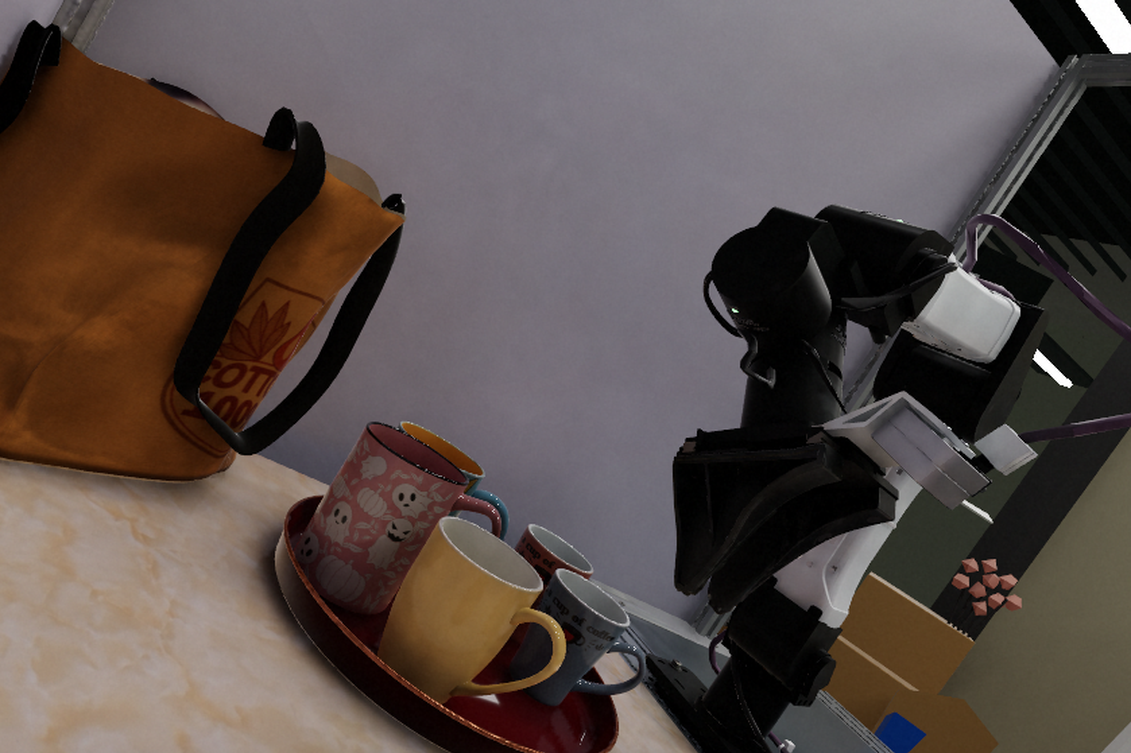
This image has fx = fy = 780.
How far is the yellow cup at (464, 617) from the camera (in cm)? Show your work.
Physical size ≈ 11.1 cm
Opposite edges: (403, 581), (554, 672)
Size in the image = √((554 − 403)² + (672 − 581)²) = 176 px
Distance from the camera = focal length × physical size ÷ size in the image = 780 × 11.1 ÷ 176 = 49.2 cm
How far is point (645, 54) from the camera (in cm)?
86.4
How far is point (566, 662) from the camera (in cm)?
59.2
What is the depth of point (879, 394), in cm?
69.9
